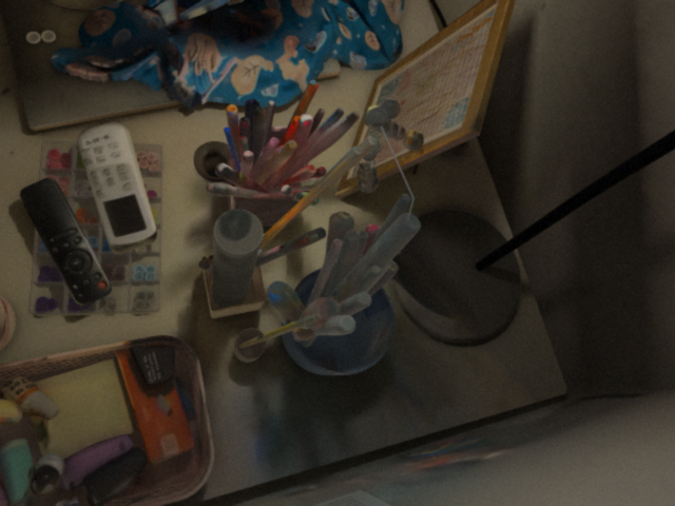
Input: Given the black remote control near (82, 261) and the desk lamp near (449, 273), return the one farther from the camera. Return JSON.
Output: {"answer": "desk lamp"}
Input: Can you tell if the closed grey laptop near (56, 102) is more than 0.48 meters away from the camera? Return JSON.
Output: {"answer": true}
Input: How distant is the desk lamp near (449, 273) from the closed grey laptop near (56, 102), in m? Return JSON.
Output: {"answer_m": 0.488}
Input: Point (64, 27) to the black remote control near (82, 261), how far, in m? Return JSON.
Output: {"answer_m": 0.289}
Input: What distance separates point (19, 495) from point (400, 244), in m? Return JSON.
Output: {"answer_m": 0.394}
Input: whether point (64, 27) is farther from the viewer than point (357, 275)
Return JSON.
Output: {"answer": true}
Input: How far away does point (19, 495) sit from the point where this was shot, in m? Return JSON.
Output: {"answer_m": 0.469}
